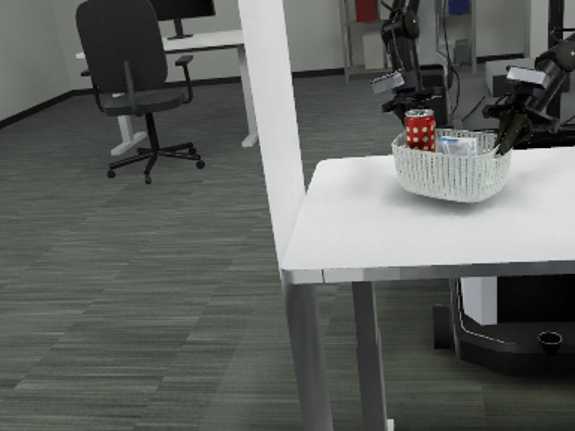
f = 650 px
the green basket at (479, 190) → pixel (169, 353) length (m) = 1.4
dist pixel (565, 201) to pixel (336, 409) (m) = 1.0
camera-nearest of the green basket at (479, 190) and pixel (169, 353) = green basket at (479, 190)
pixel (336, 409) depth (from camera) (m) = 1.9
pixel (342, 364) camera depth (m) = 2.1
